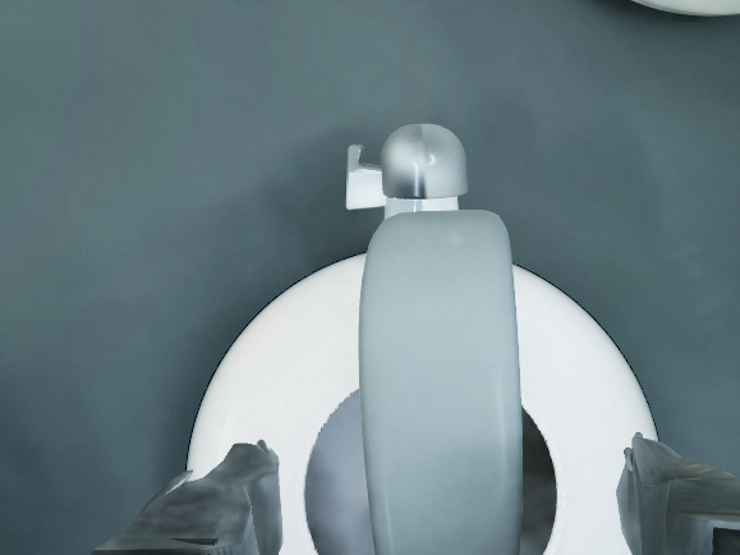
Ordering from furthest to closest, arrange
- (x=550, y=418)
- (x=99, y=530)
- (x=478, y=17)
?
(x=478, y=17)
(x=99, y=530)
(x=550, y=418)

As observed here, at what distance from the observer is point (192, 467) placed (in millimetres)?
214

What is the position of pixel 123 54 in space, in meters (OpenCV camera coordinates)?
(-0.074, -0.067, 0.275)

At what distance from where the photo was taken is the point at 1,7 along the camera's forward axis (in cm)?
27.9

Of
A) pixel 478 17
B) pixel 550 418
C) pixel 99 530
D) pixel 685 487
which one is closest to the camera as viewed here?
pixel 685 487

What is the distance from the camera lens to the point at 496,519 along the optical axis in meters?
0.13

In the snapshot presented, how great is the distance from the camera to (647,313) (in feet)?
0.85

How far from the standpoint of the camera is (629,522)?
4.78 inches

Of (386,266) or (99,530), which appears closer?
(386,266)

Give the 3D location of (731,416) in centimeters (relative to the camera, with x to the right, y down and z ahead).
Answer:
(10.2, 3.9, 25.3)

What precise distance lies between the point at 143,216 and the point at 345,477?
96 mm

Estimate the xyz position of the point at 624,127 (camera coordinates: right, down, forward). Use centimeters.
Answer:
(7.6, -4.5, 26.8)

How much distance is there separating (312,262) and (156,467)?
7.3 centimetres

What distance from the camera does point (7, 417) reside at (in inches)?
10.18

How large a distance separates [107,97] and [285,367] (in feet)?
0.39

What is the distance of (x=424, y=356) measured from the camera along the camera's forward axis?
13.3 centimetres

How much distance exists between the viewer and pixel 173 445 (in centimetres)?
25.6

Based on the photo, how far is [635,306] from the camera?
0.26m

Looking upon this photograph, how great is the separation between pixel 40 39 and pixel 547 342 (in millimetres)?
181

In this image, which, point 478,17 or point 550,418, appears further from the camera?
point 478,17

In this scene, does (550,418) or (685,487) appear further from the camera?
(550,418)

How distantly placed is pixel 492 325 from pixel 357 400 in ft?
0.41

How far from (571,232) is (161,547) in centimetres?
19.3
